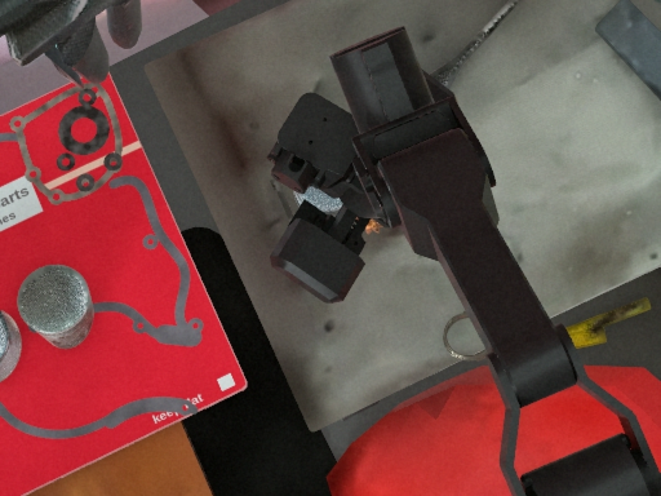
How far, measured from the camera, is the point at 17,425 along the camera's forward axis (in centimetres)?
151.5

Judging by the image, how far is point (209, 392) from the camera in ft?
4.97

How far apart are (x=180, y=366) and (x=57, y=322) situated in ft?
0.36

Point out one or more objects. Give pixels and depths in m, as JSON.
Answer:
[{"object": "coil spring", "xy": [474, 357], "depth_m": 1.579}, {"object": "silver metal cylinder", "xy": [52, 311], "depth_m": 1.477}]

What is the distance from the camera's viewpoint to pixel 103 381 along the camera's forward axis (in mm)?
1520

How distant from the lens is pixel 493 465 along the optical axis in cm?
162.1

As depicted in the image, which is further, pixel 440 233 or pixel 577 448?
pixel 577 448

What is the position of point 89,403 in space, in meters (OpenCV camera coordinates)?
(-0.196, 0.126, 1.517)

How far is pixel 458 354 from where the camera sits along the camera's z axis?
1.58m

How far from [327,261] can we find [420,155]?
178 millimetres

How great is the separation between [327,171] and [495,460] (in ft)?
1.27

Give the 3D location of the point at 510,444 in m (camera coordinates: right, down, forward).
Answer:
(0.105, 0.115, 1.092)

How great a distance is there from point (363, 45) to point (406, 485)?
0.48m

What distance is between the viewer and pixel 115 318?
1.53 metres

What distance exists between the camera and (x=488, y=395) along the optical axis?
1.65 m

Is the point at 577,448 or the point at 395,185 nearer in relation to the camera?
the point at 395,185

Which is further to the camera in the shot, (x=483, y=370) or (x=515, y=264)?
(x=483, y=370)

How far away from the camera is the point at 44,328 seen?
1476mm
